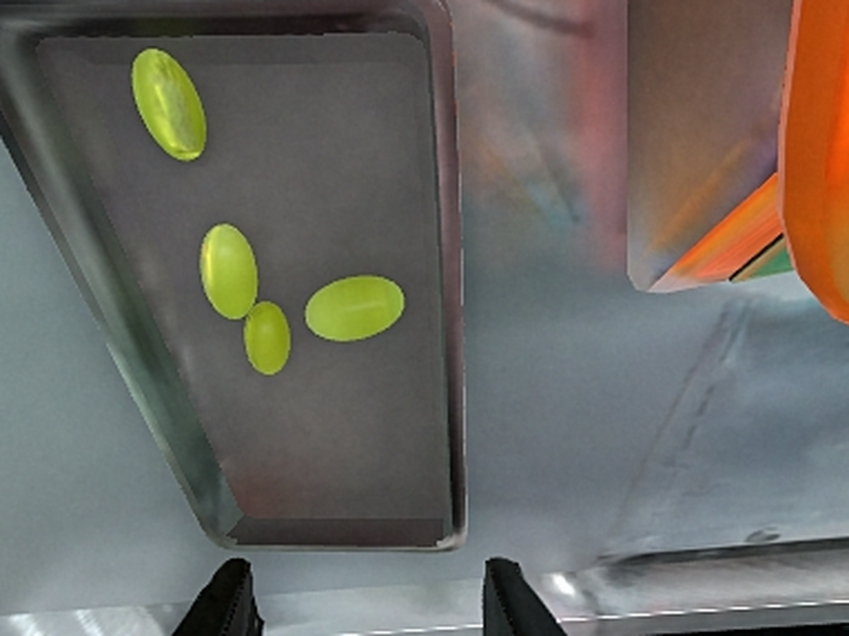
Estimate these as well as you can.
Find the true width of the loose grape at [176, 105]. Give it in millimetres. 17 millimetres
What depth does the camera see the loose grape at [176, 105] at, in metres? 0.141 metres
